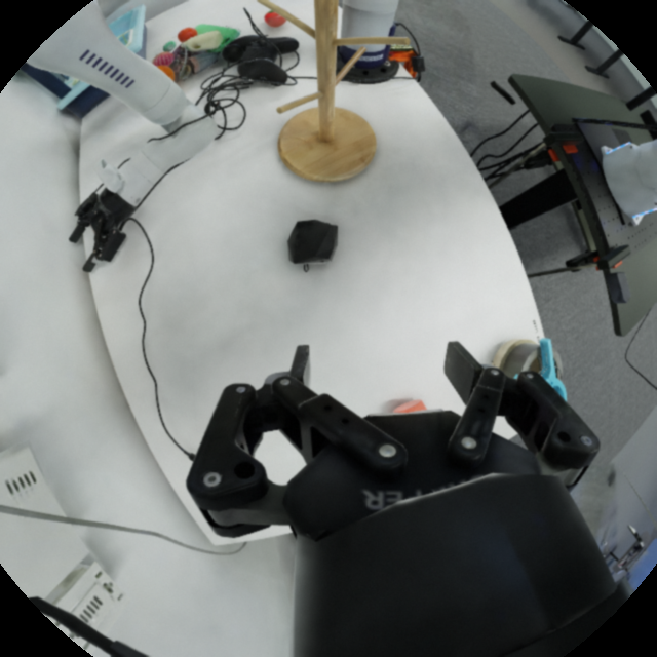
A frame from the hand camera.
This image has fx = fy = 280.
Query: What forward distance along the tool axis separates the fingertips from the cream tape roll at [505, 350]?
A: 93 mm B: 43 mm C: 199 mm D: 425 mm
Result: C
Query: how far should the hand go to the side and up or down to be in front of the wooden mug tree at [327, 157]
A: 34 mm to the right / 190 mm up B: 34 mm to the right / 190 mm down C: 34 mm to the left / 190 mm up D: 34 mm to the left / 190 mm down
Result: C
Query: In the gripper's frame of reference, is the black faceted block at [320, 238] up or down from the jaws' axis, and how much?
A: 58 mm down B: 58 mm up
Result: B
Query: Operator question: is the black faceted block at [320, 238] on the right of the gripper?
A: Yes B: No
Result: B
Query: How much more must the gripper move forward for its fingers to be level with the wooden mug tree at [327, 157]?
A: 92 mm B: 302 mm C: 167 mm D: 51 mm
Result: B
Query: Ignoring left-right and up-down, how far ahead of the fingers along the approach axis is the black faceted block at [320, 238]?
A: 631 mm B: 369 mm C: 216 mm
Result: C
Query: Quick check: fingertips to the spot at pixel [407, 248], along the approach axis, how far?
A: 72 mm B: 268 mm C: 139 mm
Result: B
Query: How far should the hand move laterally to line up with the cream tape roll at [505, 350]?
A: 256 mm to the right B: 256 mm to the left
Result: A
